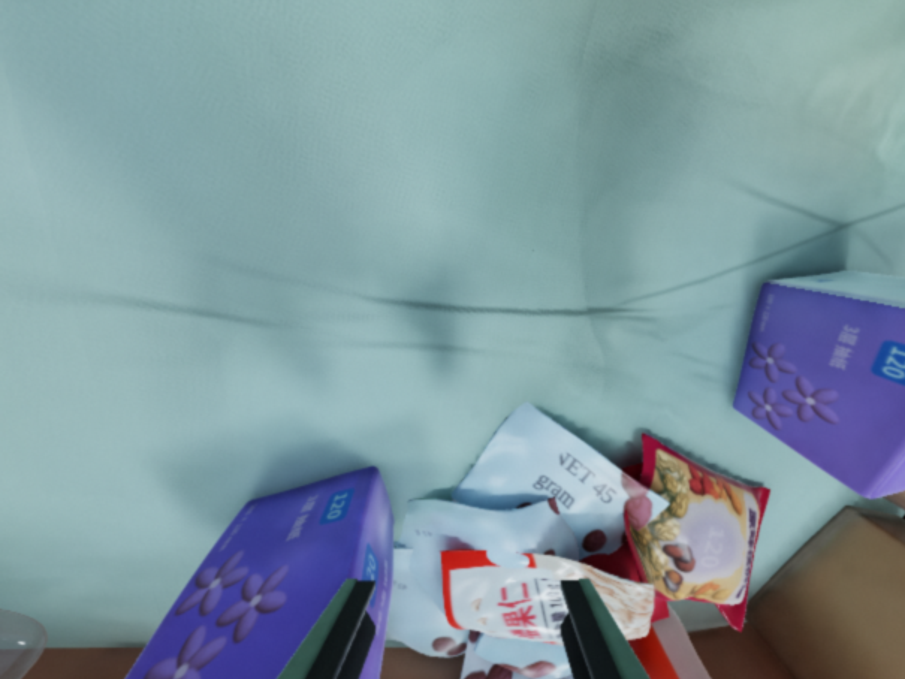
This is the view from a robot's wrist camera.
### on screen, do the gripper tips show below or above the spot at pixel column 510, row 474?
below

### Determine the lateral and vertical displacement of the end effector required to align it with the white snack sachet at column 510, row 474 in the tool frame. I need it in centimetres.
right: 3.0 and up: 0.2

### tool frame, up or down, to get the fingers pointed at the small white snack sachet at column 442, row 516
down

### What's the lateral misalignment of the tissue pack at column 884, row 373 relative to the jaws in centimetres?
right: 23.3

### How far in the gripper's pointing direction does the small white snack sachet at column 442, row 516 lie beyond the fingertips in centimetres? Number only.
11.9

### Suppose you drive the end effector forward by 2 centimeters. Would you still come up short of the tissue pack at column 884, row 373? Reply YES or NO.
YES

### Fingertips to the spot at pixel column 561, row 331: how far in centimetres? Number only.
15.7

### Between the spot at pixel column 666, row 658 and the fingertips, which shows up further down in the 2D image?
the spot at pixel column 666, row 658

